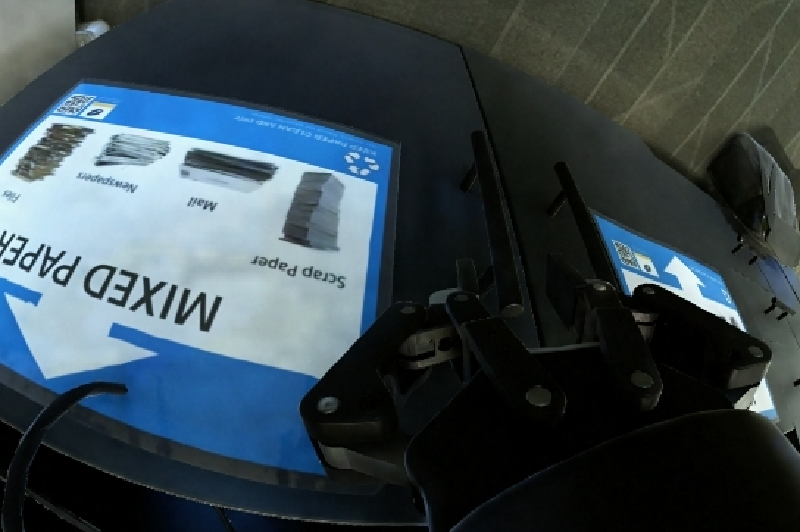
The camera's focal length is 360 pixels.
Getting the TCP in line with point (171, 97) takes 0.230 metres left and 0.106 metres up.
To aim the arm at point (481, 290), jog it 0.010 metres left and 0.017 metres down.
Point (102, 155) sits 0.249 metres from the gripper's fingertips.
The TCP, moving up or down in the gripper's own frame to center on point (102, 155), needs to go 0.074 metres up.
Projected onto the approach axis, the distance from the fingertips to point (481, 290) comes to 0.017 metres.
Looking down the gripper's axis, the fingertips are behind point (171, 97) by 0.077 metres.
